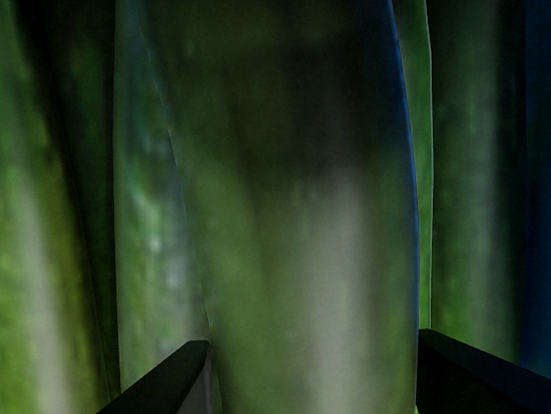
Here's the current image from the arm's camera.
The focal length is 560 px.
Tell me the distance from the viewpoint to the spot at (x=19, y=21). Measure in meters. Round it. Roughly 0.14 m.
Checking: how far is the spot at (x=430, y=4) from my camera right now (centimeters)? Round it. The camera is 15 cm from the spot at (x=430, y=4).
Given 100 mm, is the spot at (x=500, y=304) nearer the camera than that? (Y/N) N
